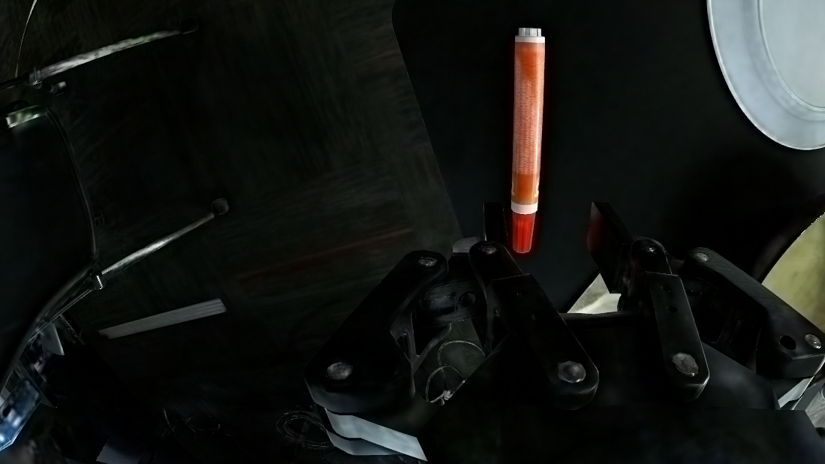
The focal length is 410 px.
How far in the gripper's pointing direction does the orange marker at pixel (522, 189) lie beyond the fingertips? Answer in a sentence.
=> I'd say 59 millimeters.
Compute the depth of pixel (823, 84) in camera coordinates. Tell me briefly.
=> Close to 182 millimeters.
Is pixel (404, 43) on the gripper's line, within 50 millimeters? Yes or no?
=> no
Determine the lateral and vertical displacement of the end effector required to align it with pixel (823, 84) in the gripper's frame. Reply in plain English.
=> 207 millimeters to the right and 80 millimeters up to line up with pixel (823, 84).
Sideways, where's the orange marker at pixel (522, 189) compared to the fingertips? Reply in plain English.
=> Roughly 2 millimeters to the left for the orange marker at pixel (522, 189).
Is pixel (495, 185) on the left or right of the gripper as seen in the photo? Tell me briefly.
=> Looks like left.
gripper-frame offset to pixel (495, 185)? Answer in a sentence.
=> Using the gripper's own axes, the move from the fingertips to pixel (495, 185) is 16 millimeters to the left, 13 millimeters down and 75 millimeters forward.
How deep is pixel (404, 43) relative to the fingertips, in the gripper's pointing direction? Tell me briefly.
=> Approx. 76 millimeters.
